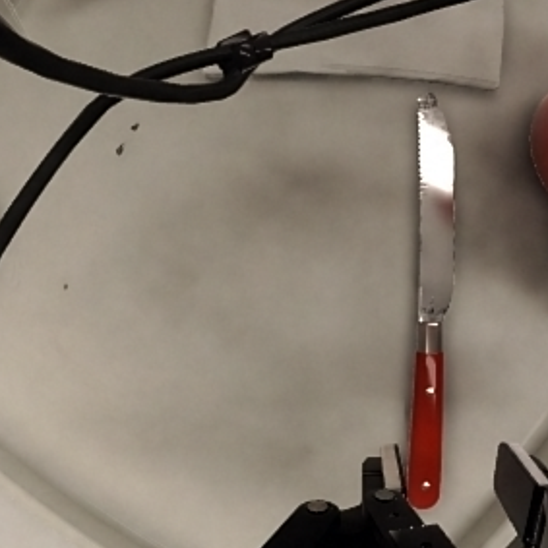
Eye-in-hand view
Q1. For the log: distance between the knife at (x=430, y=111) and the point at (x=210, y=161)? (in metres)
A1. 0.108 m.

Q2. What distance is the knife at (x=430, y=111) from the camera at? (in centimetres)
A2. 20.0 cm.

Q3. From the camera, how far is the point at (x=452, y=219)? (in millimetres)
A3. 200 mm.

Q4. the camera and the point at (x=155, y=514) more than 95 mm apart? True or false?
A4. True.

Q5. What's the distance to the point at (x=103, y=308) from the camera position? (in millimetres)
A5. 235 mm.

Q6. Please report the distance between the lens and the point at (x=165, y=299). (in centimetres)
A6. 22.9 cm.

